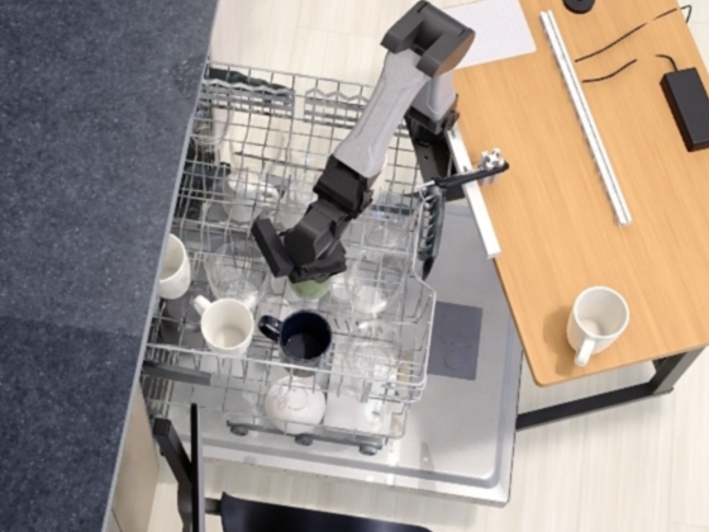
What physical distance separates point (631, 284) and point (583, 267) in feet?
0.260

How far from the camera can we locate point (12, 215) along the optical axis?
203.6cm

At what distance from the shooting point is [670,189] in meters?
2.239

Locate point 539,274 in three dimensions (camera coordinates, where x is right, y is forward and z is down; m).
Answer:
(0.293, 2.169, 0.013)

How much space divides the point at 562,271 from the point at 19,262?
2.743 ft

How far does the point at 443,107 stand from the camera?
215.6 centimetres

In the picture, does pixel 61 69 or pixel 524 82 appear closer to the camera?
pixel 61 69

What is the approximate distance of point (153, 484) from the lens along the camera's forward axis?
8.512 feet

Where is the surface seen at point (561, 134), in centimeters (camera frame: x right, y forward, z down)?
(34.2, 226.9, -21.6)

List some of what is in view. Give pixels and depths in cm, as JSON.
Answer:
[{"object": "white cup", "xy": [591, 322], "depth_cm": 213.3}, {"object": "dishwasher rack", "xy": [189, 234], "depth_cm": 239.0}, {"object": "dark blue cup", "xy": [299, 348], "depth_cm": 225.4}]

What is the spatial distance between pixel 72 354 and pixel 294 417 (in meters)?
0.620

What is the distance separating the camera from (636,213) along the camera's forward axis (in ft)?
7.280

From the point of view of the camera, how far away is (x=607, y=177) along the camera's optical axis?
2.220 m

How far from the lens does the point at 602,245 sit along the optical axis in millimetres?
2194

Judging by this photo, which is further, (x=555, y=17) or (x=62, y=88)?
(x=555, y=17)

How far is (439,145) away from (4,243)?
74.1cm

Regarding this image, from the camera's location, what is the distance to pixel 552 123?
227.6 centimetres

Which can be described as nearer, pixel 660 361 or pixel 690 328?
pixel 690 328
